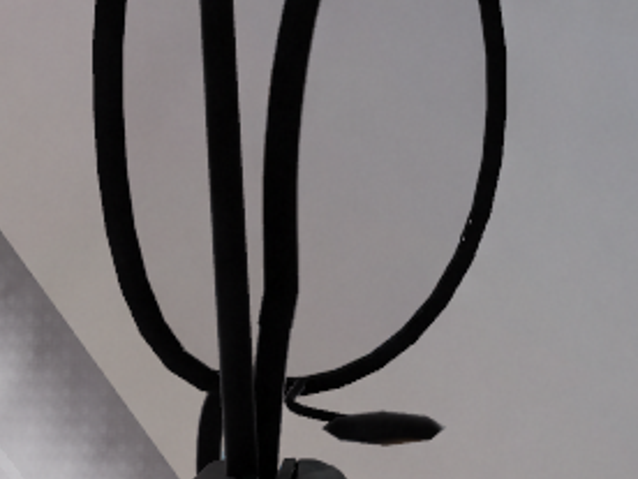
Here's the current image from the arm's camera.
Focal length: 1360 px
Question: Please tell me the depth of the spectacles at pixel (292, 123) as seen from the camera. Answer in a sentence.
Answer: The estimated depth of the spectacles at pixel (292, 123) from the camera is 3.9 inches.

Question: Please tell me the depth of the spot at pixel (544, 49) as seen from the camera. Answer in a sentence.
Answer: The estimated depth of the spot at pixel (544, 49) from the camera is 8.1 inches.

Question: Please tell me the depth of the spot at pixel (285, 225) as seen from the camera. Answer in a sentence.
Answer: The estimated depth of the spot at pixel (285, 225) from the camera is 3.9 inches.

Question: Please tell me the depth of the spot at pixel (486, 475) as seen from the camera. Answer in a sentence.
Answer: The estimated depth of the spot at pixel (486, 475) from the camera is 10.1 inches.

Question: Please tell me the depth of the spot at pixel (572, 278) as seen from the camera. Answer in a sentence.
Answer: The estimated depth of the spot at pixel (572, 278) from the camera is 8.8 inches.

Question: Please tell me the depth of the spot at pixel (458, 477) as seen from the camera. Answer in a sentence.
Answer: The estimated depth of the spot at pixel (458, 477) from the camera is 10.3 inches.

